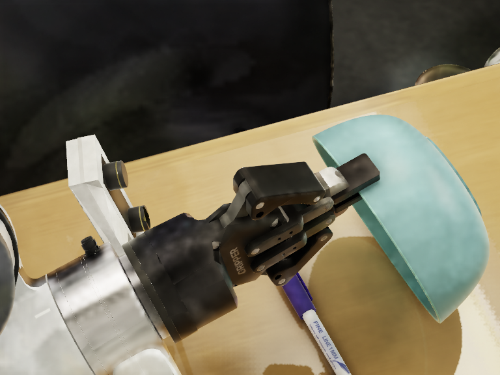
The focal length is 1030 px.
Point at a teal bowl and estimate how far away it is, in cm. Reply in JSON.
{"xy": [420, 186], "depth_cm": 70.3}
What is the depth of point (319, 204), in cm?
68.5
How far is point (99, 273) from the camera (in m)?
0.654
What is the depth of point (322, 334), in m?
0.804
